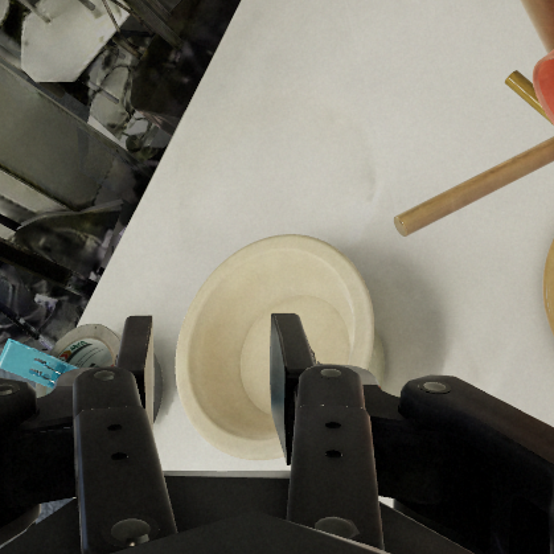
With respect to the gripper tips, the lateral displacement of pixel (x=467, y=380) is 173 millimeters to the right.
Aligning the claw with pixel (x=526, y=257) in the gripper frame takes 216 millimeters to the right and 66 millimeters down.
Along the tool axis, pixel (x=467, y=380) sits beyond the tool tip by 306 millimeters.
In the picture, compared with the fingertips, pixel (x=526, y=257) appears higher.
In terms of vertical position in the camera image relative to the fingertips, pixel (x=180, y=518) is further down.
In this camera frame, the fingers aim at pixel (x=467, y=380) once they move down.
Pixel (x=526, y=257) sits 541 millimeters from the camera.
